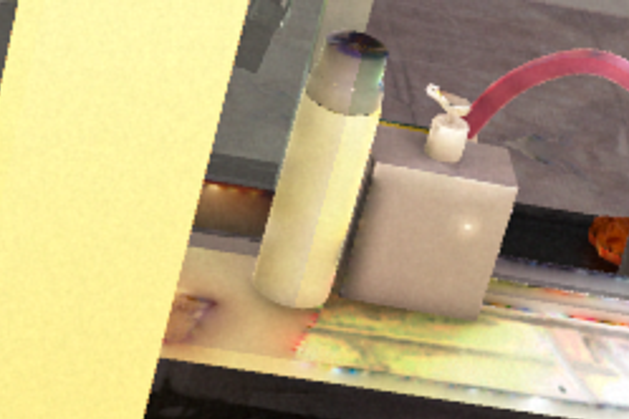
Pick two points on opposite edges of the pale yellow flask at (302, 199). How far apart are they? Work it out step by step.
Actual size: about 5.8 cm
Edge pixels: (275, 192), (350, 212)
Size in pixels = sqrt((350 - 275)^2 + (212 - 192)^2) = 78 px
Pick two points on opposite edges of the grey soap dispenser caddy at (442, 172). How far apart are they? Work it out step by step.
Actual size: about 16.9 cm
Edge pixels: (404, 307), (464, 98)
Size in pixels = sqrt((464 - 404)^2 + (307 - 98)^2) = 217 px
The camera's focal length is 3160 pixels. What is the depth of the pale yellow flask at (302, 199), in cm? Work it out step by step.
Depth = focal length * actual size / size in pixels = 3160 * 5.8 / 78 = 235.0 cm
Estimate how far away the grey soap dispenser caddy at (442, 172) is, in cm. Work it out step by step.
Depth = focal length * actual size / size in pixels = 3160 * 16.9 / 217 = 246.1 cm
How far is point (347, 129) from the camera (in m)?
2.314
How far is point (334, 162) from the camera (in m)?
2.328
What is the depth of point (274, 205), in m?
2.375
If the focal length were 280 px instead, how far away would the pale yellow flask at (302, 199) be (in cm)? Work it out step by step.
Depth = focal length * actual size / size in pixels = 280 * 5.8 / 78 = 20.8 cm
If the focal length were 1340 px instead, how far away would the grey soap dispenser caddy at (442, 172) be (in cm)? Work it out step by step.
Depth = focal length * actual size / size in pixels = 1340 * 16.9 / 217 = 104.4 cm
